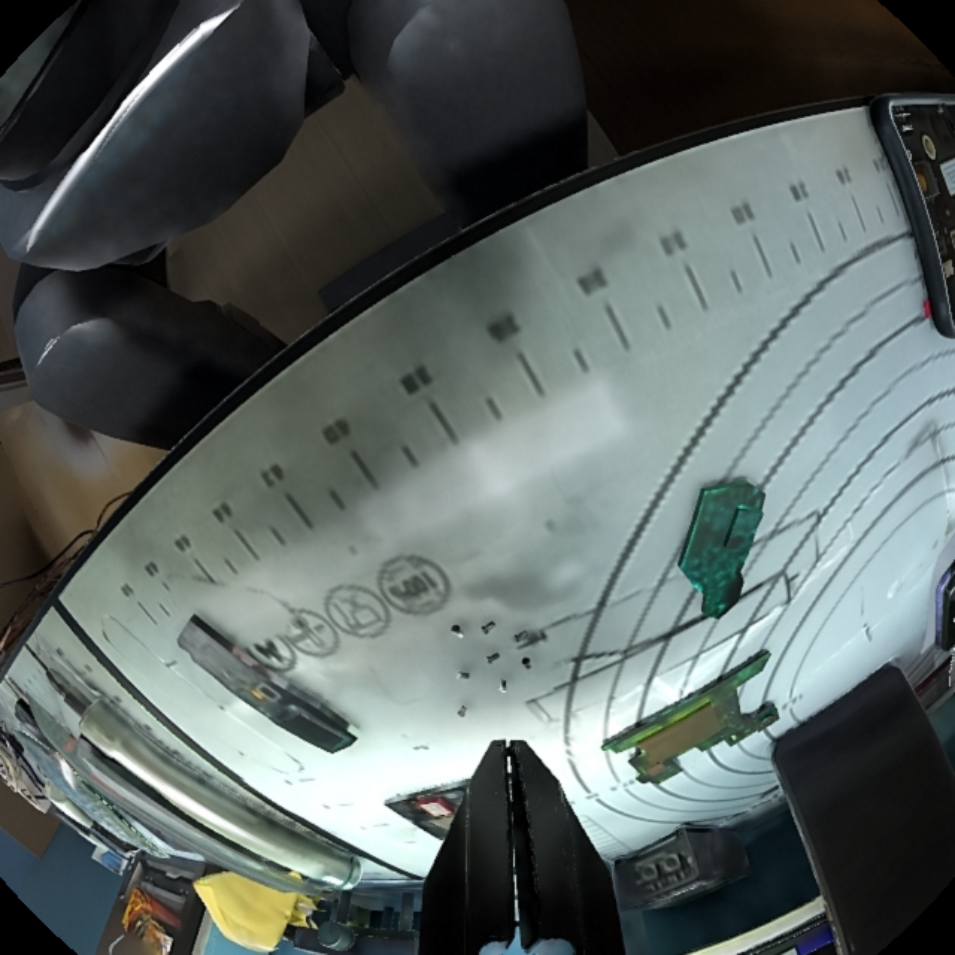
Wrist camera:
the long metallic cylinder at <148, 760> horizontal side vs hand:
left
gripper advance to level with the dark electronic module at <196, 640>:
18 millimetres
wrist frame vert delta from the gripper's centerline to the long metallic cylinder at <148, 760>:
77 millimetres down
lateral gap from the gripper to the green motherboard at <661, 742>:
57 millimetres right
measured fingertip distance to the green circuit board at <725, 554>:
72 millimetres
gripper line-up move for the dark electronic module at <196, 640>:
94 millimetres left, then 11 millimetres up
the green motherboard at <661, 742> distance along gripper axis:
17 millimetres
